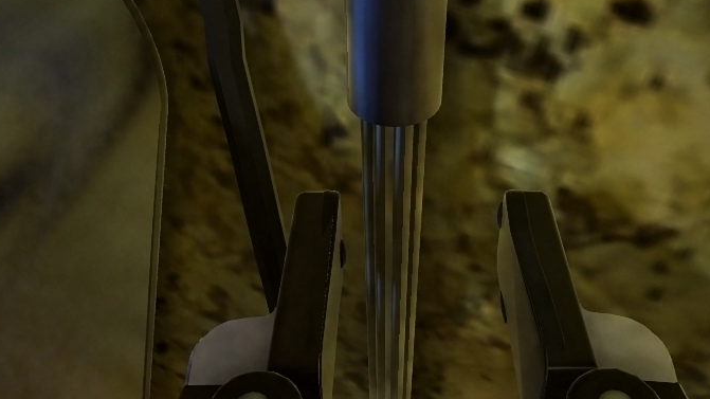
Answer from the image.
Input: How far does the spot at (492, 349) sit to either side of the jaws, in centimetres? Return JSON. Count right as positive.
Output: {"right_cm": 2.1}
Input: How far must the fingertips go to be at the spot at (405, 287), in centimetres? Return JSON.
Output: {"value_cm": 2.7}
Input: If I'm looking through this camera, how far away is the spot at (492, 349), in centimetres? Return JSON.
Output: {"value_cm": 19.1}
